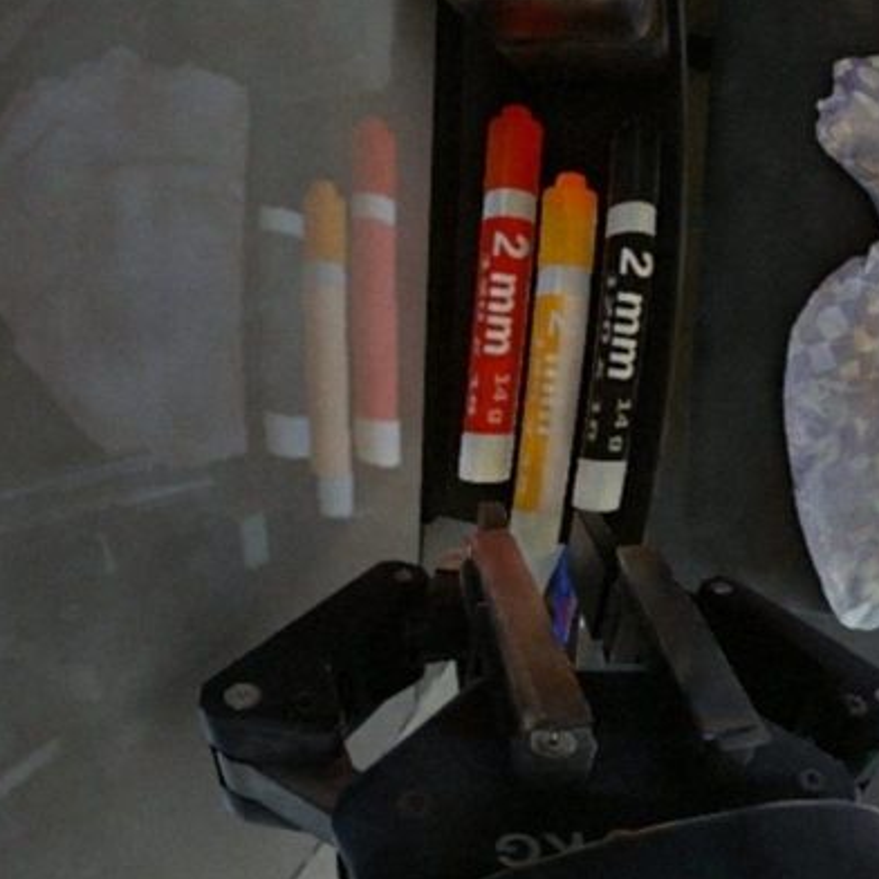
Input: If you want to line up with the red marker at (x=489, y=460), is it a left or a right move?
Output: left
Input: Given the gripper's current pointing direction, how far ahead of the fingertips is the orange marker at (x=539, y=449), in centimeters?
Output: around 1.4 cm
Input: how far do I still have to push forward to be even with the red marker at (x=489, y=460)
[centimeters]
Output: around 2.1 cm
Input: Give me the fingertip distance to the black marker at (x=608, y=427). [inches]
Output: around 1.5 in
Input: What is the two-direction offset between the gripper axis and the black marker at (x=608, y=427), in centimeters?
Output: 2.1 cm to the right; 3.3 cm up
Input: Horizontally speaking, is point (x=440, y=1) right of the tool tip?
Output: no
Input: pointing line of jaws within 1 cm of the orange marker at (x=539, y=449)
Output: no
